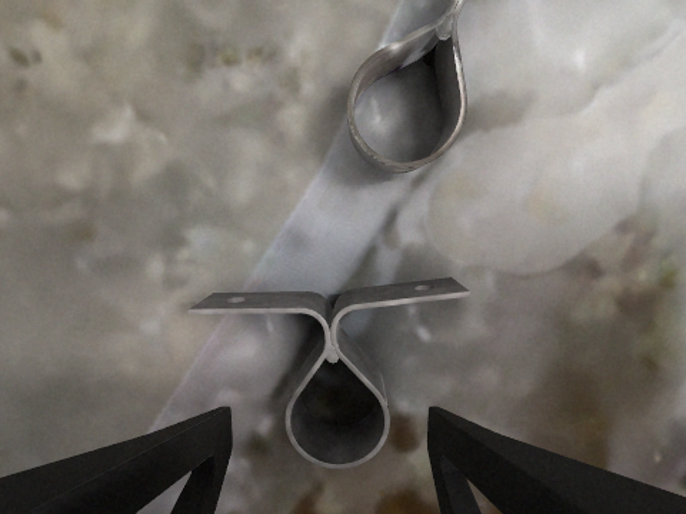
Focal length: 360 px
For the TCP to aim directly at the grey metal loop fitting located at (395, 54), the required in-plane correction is 2.1 cm to the right and 11.4 cm up.
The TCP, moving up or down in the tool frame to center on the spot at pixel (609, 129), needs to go 9.4 cm up.
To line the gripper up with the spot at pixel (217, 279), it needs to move 4.7 cm to the left.
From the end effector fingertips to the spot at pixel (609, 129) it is 14.5 cm.
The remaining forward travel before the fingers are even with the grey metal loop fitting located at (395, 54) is 2.3 cm.
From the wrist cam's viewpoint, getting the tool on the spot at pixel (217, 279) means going up.
